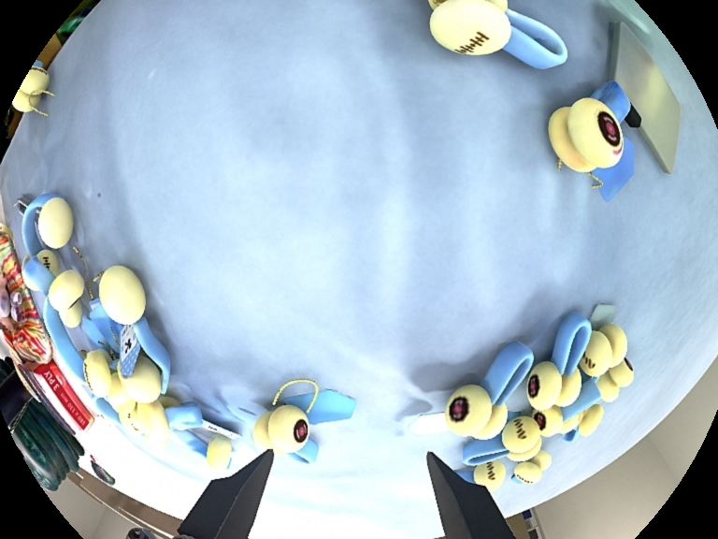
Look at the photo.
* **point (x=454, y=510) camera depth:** 5 centimeters
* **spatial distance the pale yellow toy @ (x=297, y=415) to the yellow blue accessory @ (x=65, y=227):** 26 centimeters
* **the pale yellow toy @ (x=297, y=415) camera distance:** 19 centimeters
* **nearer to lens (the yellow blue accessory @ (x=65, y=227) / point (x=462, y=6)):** Point (x=462, y=6)
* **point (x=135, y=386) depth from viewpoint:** 15 centimeters
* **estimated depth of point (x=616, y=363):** 15 centimeters
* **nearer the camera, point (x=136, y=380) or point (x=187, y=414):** Point (x=136, y=380)
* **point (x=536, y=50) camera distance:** 9 centimeters
